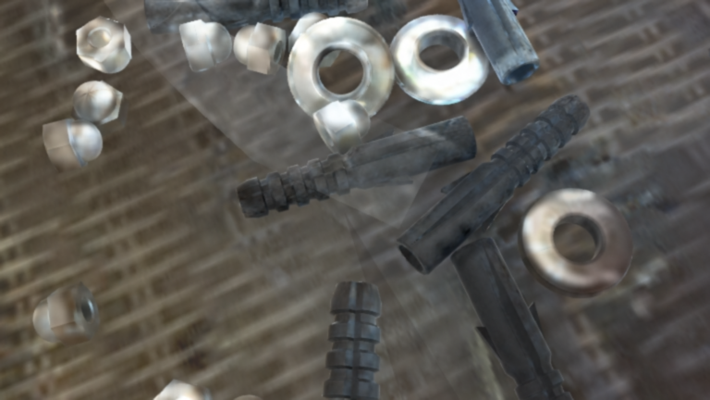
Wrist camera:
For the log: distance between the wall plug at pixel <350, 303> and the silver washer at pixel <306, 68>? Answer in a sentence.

Taking depth into account, the wall plug at pixel <350, 303> and the silver washer at pixel <306, 68> are 64mm apart.

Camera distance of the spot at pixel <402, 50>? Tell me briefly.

The spot at pixel <402, 50> sits 167mm from the camera.

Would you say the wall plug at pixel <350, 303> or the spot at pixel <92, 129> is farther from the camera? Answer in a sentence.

Of the wall plug at pixel <350, 303> and the spot at pixel <92, 129>, the more remote from the camera is the spot at pixel <92, 129>.

